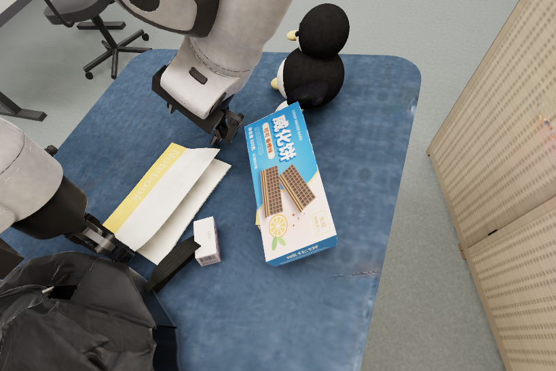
Quick check: width of the blue cookie box near [275, 140]? Answer: 3.4 inches
From where this photo was taken, how far away is the blue cookie box near [275, 140]? Answer: 13.9 inches
